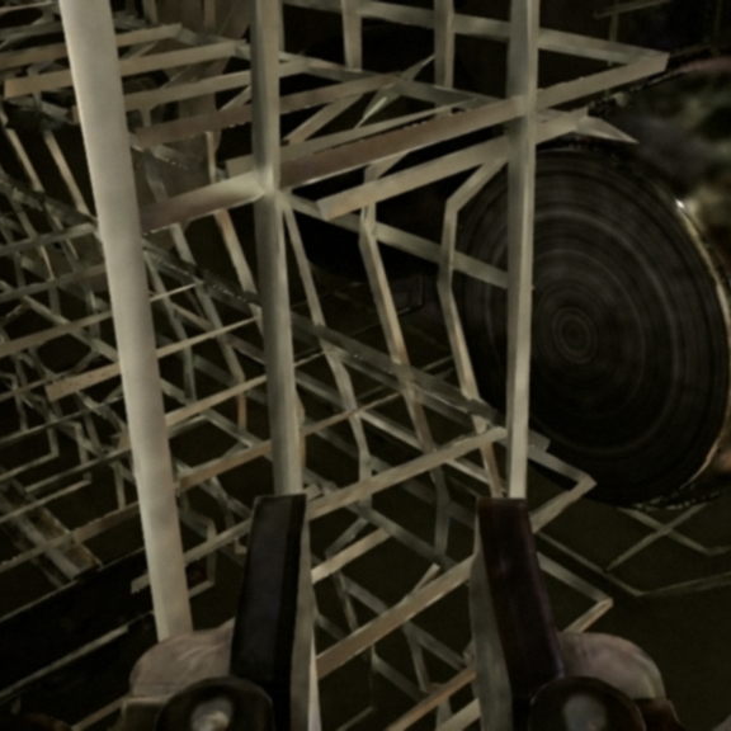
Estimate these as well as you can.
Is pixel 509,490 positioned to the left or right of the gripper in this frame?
right
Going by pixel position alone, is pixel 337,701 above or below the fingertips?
below
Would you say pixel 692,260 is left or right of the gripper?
right
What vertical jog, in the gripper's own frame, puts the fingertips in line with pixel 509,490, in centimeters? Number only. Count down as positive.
5.9
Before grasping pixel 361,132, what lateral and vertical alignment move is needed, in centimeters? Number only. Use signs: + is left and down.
(0.7, -1.8)
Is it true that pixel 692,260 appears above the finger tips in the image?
yes
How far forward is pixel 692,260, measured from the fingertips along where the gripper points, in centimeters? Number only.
33.0
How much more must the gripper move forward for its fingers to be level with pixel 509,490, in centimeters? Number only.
9.9
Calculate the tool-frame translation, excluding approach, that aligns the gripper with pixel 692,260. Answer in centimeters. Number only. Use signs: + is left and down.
(-13.9, 9.5)
